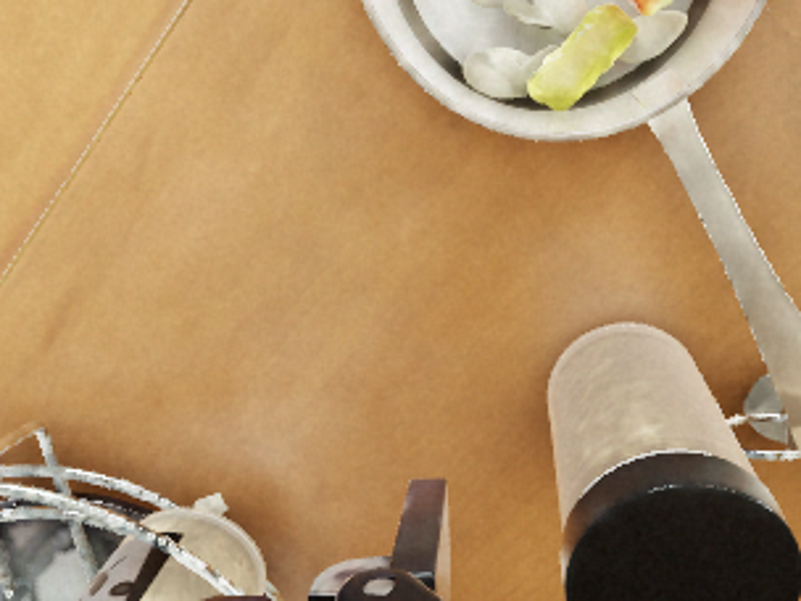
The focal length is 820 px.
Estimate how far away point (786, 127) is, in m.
0.207
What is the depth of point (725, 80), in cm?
20.3
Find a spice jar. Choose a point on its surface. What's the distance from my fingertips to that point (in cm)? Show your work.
Where the fingertips would meet: at (642, 498), depth ≈ 16.8 cm
Spice jar: at (602, 428), depth ≈ 17.6 cm
Forward = object depth - fingertip depth = 17.6 - 16.8 = 0.8 cm
Right of the fingertips ≈ -0.7 cm
Down from the fingertips ≈ -1.4 cm
Total distance = √(forward² + right² + down²) = √(0.8² + (-0.7)² + (-1.4)²) = 1.8 cm
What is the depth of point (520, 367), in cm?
23.5
